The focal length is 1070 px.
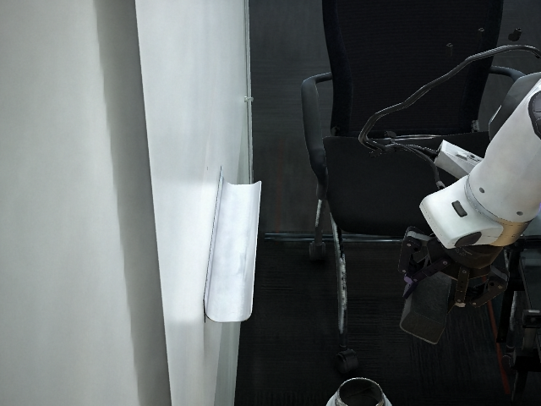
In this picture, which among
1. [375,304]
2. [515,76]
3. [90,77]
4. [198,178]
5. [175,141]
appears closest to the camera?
[90,77]

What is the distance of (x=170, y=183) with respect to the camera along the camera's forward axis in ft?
3.199

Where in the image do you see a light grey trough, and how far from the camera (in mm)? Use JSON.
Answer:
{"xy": [226, 302], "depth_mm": 1337}

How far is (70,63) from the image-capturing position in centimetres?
67.4

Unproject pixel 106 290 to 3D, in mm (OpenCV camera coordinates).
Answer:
(-124, 66, 803)

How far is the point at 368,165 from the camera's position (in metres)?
2.711

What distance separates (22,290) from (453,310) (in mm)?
2423

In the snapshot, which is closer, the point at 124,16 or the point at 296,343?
the point at 124,16

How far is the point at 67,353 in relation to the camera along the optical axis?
66.2cm

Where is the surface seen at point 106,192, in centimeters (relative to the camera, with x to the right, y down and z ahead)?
(-12.3, -0.8, 80.7)

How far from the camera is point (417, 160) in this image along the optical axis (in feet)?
9.002

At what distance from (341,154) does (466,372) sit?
0.634 m

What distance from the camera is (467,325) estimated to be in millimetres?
2832

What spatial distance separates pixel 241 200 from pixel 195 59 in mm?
370

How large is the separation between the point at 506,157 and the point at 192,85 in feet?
1.135

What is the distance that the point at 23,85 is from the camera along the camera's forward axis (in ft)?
1.819

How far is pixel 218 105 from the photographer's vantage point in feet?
4.957

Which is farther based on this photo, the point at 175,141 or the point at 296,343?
the point at 296,343
